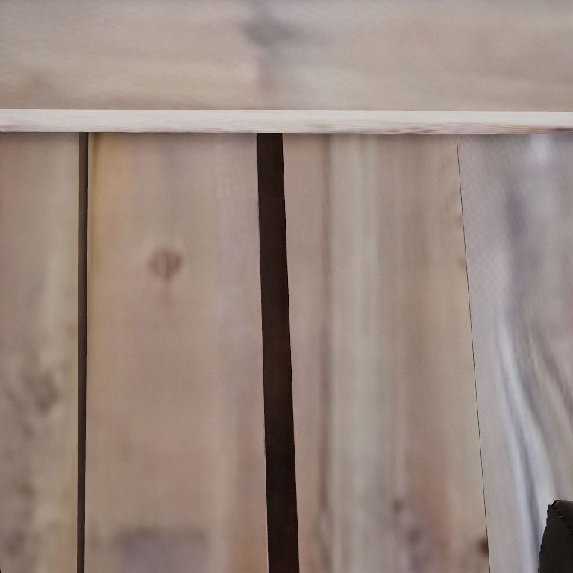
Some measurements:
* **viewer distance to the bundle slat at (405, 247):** 214 mm
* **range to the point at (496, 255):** 214 mm
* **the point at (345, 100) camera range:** 200 mm
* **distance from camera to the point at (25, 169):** 220 mm
